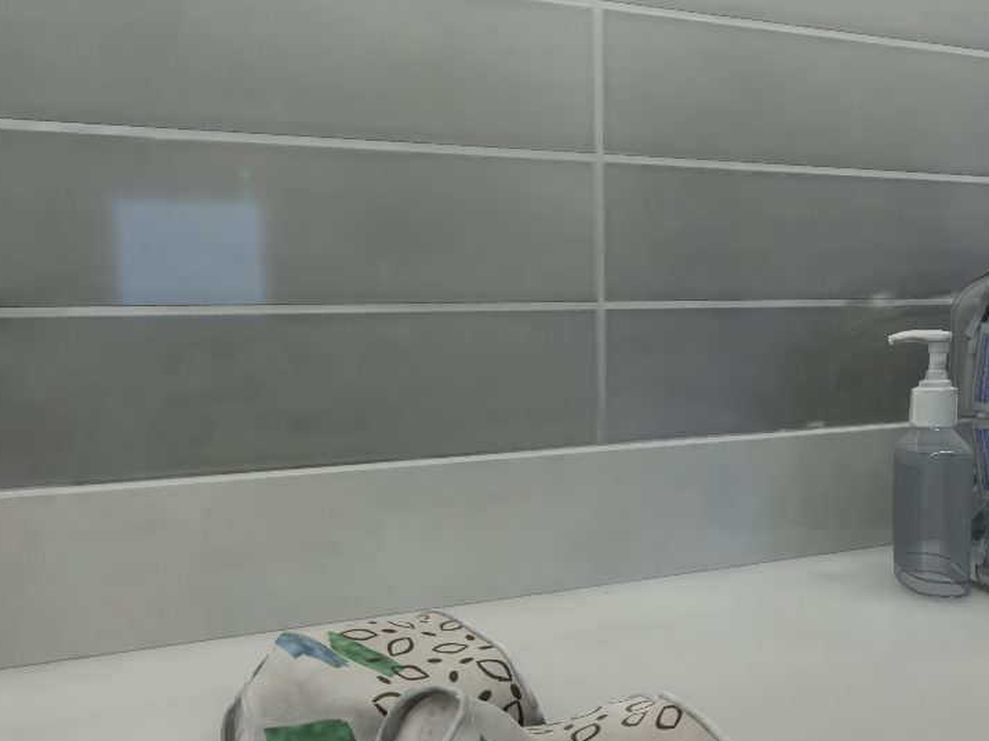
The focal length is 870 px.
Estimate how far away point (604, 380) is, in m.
0.630
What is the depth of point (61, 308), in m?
0.498
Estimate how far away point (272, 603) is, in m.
0.538
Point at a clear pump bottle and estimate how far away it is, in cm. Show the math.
Position in the image: (948, 473)
Opposite edges: (933, 427), (933, 597)
Size in pixels = 597 − 427 = 170 px
Physical size ≈ 11.1 cm
Distance from the camera = focal length × physical size ÷ size in pixels = 870 × 11.1 ÷ 170 = 56.8 cm
